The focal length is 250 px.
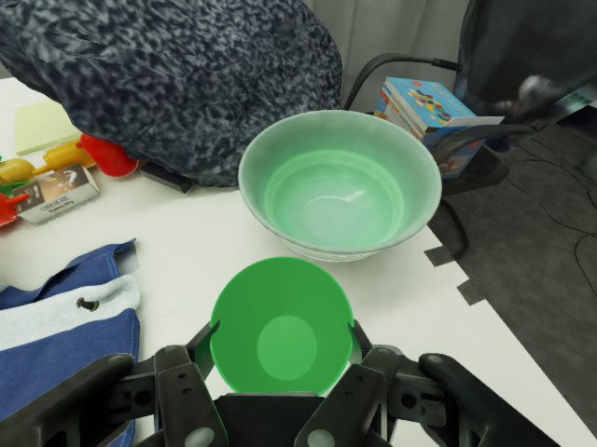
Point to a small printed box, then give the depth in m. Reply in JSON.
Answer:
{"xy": [57, 194], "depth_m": 0.288}

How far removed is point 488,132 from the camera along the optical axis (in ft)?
1.922

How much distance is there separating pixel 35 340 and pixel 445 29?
155.4cm

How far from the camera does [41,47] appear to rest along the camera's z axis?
196 mm

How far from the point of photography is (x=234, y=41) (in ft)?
0.962

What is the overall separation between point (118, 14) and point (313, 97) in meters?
0.217

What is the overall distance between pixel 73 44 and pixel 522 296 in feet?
4.635

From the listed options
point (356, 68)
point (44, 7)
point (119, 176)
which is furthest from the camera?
point (356, 68)

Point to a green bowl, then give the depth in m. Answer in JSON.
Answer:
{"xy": [339, 193], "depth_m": 0.293}

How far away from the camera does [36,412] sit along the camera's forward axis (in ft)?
0.225

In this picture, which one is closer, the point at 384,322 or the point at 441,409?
the point at 441,409

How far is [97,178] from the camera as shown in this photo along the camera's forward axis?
332mm

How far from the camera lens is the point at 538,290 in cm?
101.9

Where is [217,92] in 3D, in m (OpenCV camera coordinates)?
(-0.091, -0.147, 0.283)

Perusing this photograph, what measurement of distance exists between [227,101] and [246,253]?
177 mm

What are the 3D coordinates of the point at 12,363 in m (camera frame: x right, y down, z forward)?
(-0.229, 0.113, 0.202)

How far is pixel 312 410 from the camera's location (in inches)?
2.86

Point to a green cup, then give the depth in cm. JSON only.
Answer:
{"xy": [268, 323], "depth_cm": 20.8}

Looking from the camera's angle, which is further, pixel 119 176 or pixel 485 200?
pixel 485 200

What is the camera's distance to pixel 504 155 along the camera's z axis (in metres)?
1.485
